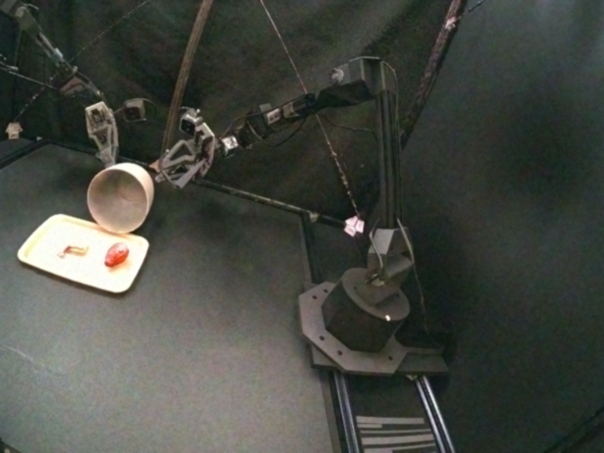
In this photo, of the reddish oval toy located at column 119, row 256 and the surface at column 566, row 340, the more distant one is the reddish oval toy located at column 119, row 256.
The z-distance from the camera to the deep round container located at column 116, row 208 is 52 cm.
The surface at column 14, row 131 appears at a camera distance of 59 cm.
